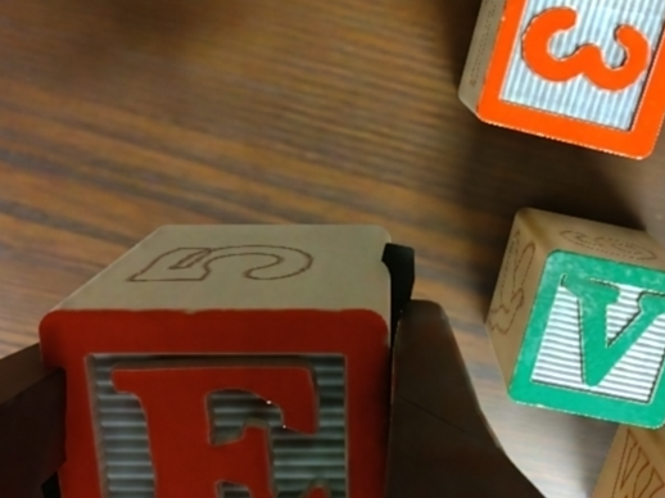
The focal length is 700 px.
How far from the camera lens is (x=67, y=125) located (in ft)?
0.480

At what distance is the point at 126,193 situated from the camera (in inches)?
5.90

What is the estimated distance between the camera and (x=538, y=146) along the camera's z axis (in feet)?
0.460

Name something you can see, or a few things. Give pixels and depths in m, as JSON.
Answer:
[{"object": "wooden block", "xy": [571, 19], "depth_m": 0.104}]

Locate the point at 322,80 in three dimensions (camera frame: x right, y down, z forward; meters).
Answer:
(-0.002, -0.034, 0.140)

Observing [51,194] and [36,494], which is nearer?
[36,494]

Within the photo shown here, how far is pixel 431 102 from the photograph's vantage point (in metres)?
0.139

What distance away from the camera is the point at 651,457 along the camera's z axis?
13.9 cm

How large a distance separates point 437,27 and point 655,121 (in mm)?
47

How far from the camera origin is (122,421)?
6.4 cm

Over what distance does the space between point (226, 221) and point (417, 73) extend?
1.98 inches

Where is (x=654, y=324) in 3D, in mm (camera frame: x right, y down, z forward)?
(57, 13, 119)

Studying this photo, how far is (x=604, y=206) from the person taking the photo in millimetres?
143

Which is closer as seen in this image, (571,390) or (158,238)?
(158,238)

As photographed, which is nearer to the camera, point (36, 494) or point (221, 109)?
point (36, 494)

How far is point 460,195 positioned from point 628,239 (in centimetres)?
3.5

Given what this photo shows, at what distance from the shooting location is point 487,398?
6.23 inches

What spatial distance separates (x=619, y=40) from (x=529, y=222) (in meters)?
0.040
